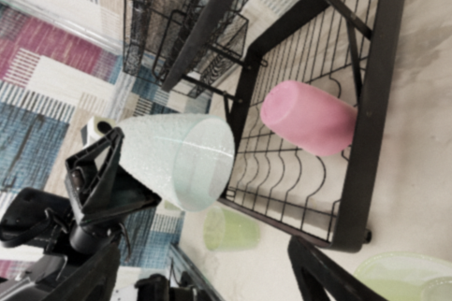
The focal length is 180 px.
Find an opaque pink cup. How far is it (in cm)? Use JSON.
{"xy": [319, 134], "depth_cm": 21.6}
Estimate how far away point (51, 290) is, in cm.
27.2
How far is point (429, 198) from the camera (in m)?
0.177
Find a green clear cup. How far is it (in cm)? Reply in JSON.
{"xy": [217, 231], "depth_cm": 38.3}
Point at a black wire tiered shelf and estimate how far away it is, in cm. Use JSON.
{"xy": [138, 63], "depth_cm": 59.5}
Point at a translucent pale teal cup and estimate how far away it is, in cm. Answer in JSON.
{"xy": [184, 178], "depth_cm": 19.3}
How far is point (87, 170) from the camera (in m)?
0.180
